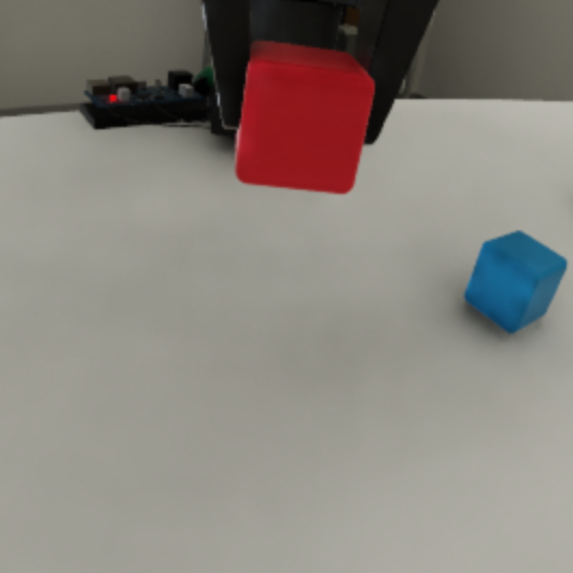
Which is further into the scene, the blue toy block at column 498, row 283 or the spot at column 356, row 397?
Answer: blue toy block at column 498, row 283
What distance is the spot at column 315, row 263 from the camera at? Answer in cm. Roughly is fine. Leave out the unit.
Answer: 21
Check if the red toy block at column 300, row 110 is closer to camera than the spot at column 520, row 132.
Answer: Yes
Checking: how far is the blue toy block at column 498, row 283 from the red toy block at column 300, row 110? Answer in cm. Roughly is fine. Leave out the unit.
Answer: 11
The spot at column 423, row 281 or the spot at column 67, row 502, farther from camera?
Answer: spot at column 423, row 281
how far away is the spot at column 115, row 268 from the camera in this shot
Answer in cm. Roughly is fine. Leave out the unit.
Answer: 18
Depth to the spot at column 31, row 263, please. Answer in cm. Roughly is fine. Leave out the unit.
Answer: 18
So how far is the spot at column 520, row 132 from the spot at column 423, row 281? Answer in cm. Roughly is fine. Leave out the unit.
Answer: 29
